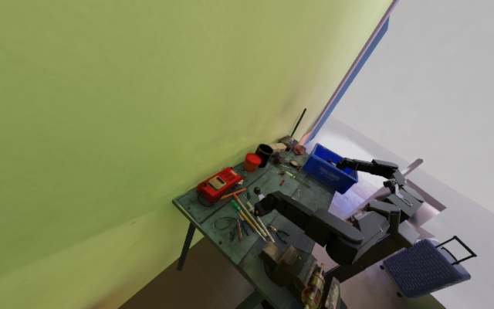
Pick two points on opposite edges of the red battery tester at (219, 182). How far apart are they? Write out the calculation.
Physical size ≈ 12.0 cm
Opposite edges: (214, 174), (225, 191)
Apparent size = √((225 − 214)² + (191 − 174)²) = 20 px
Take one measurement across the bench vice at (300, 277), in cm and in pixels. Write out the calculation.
Physical size ≈ 16.7 cm
Opposite edges: (289, 291), (317, 259)
Apparent size = √((317 − 289)² + (291 − 259)²) = 43 px
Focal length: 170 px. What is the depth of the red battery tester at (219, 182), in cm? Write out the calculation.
Distance from the camera = focal length × physical size ÷ apparent size = 170 × 12.0 ÷ 20 = 102.0 cm
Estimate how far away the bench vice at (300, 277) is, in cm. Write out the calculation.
Distance from the camera = focal length × physical size ÷ apparent size = 170 × 16.7 ÷ 43 = 66.0 cm
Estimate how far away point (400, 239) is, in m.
0.857
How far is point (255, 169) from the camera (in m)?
1.231
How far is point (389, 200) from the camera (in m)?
0.843
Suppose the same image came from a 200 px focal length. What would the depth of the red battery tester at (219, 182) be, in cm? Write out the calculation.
Distance from the camera = focal length × physical size ÷ apparent size = 200 × 12.0 ÷ 20 = 120.0 cm
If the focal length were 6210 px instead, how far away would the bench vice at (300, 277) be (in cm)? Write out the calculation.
Distance from the camera = focal length × physical size ÷ apparent size = 6210 × 16.7 ÷ 43 = 2411.8 cm
